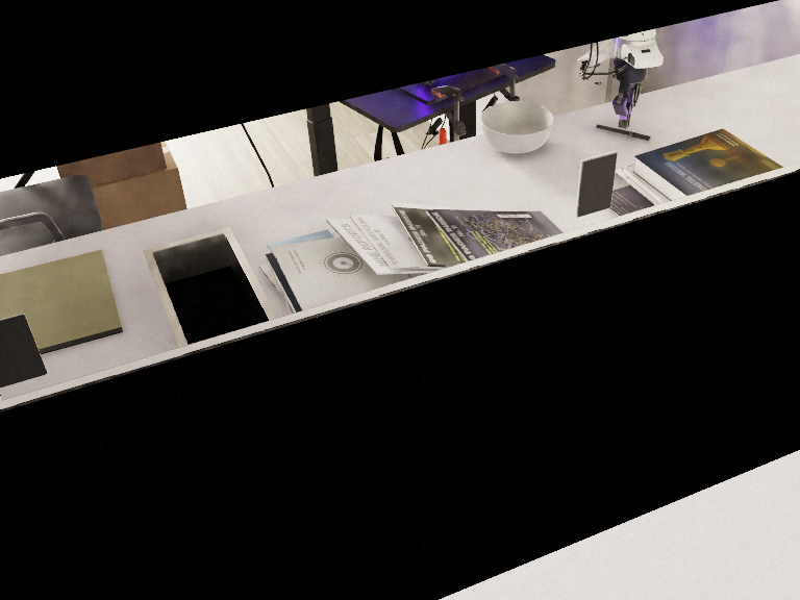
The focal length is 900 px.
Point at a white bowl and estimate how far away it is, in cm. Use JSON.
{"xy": [522, 130], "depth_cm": 219.4}
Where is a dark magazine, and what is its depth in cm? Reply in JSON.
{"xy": [429, 248], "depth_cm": 167.6}
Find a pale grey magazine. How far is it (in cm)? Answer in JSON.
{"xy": [361, 249], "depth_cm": 165.6}
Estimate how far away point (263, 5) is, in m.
1.180
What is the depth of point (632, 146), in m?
2.126
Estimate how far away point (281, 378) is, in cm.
156.2
